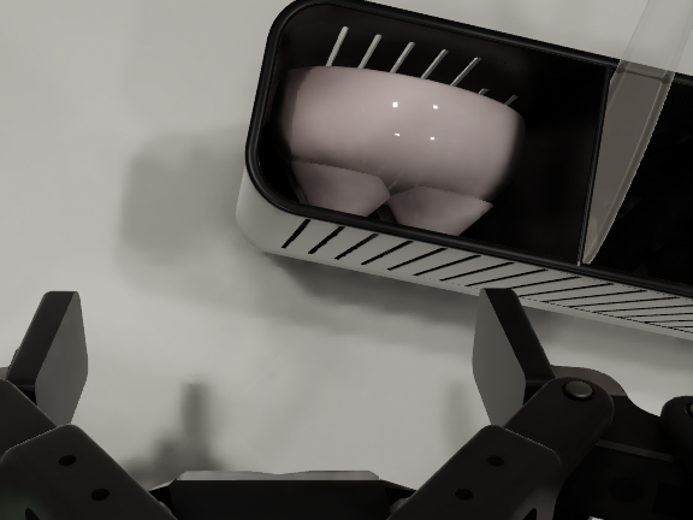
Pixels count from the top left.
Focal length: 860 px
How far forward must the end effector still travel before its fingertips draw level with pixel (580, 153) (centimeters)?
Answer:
Pixel (580, 153) is 5.7 cm ahead.
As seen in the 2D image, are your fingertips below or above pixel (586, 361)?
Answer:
The fingertips appear above pixel (586, 361) in the 2D image.
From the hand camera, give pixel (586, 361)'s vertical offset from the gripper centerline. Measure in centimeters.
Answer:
Nudge it 9.2 cm down.
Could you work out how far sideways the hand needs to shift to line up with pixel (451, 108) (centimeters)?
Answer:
5.1 cm right.
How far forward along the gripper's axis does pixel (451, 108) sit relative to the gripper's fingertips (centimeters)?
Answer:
7.2 cm in the pointing direction.
